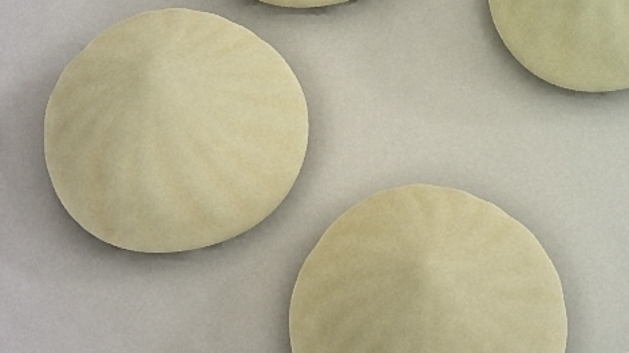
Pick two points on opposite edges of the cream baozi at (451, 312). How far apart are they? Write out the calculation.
Physical size ≈ 7.9 cm
Edges: (289, 312), (566, 312)
Size in pixels = 566 − 289 = 277 px
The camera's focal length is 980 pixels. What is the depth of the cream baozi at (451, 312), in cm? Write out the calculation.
Depth = focal length × physical size / size in pixels = 980 × 7.9 / 277 = 27.9 cm
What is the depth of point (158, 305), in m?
0.31
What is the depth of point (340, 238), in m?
0.28
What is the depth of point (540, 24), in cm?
32.8
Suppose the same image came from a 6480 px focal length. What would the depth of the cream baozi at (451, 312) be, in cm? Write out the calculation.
Depth = focal length × physical size / size in pixels = 6480 × 7.9 / 277 = 184.8 cm
